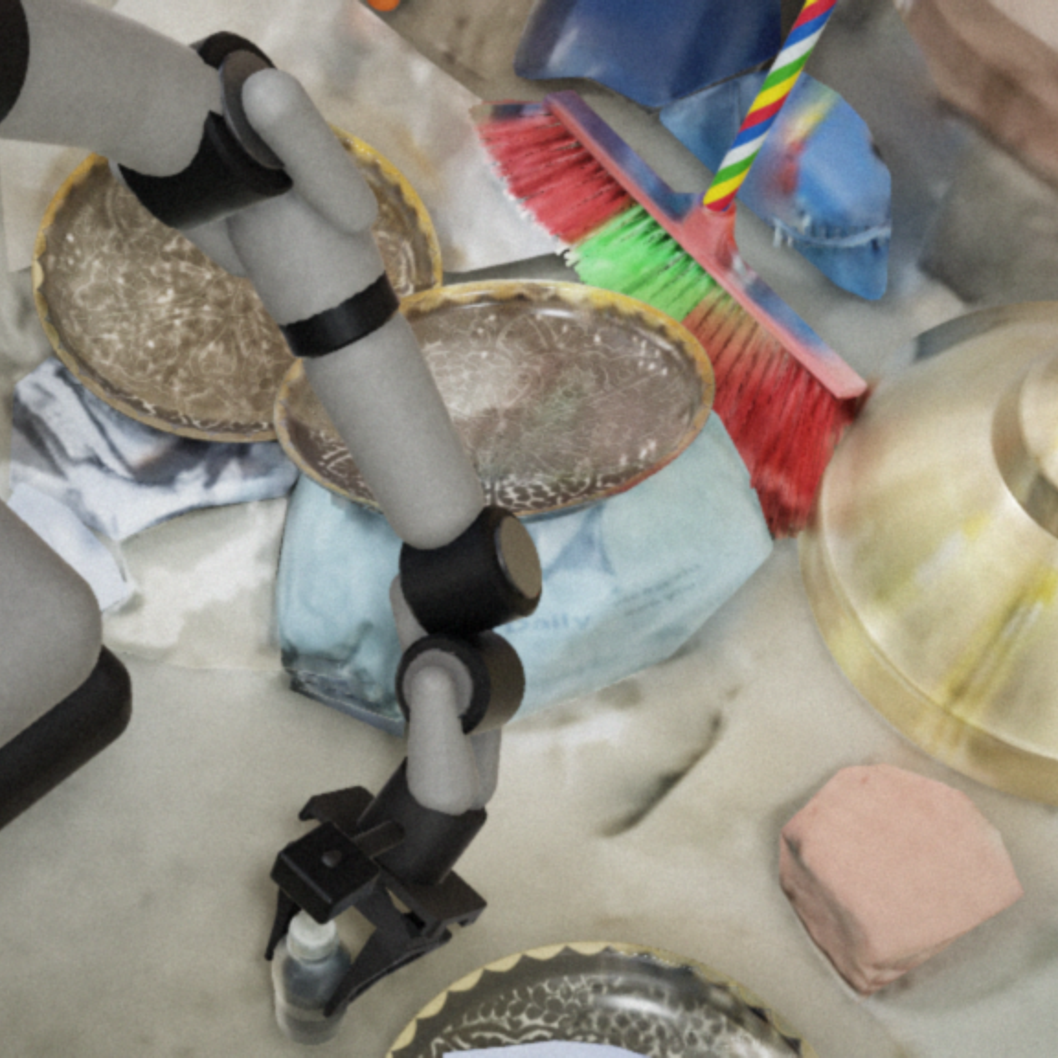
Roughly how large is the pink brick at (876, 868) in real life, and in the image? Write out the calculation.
Physical span ≈ 12.7 cm
Edge pixels: (797, 922), (974, 804)
Span in the image = √((974 - 797)² + (922 - 804)²) = 213 px
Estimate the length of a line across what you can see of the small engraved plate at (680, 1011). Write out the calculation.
Physical span ≈ 6.0 cm
Edge pixels: (601, 940), (601, 1045)
Span in the image = 1045 - 940 = 105 px
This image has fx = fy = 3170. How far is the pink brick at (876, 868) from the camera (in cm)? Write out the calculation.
Depth = focal length · physical span / span in the image = 3170 · 12.7 / 213 = 189.0 cm
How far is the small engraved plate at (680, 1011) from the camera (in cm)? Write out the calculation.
Depth = focal length · physical span / span in the image = 3170 · 6.0 / 105 = 181.1 cm
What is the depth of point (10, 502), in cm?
200.6
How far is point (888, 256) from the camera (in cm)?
210.6
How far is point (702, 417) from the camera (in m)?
1.910
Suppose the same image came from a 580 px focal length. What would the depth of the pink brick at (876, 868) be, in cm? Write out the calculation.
Depth = focal length · physical span / span in the image = 580 · 12.7 / 213 = 34.6 cm
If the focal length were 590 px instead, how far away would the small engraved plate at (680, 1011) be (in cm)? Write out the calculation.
Depth = focal length · physical span / span in the image = 590 · 6.0 / 105 = 33.7 cm
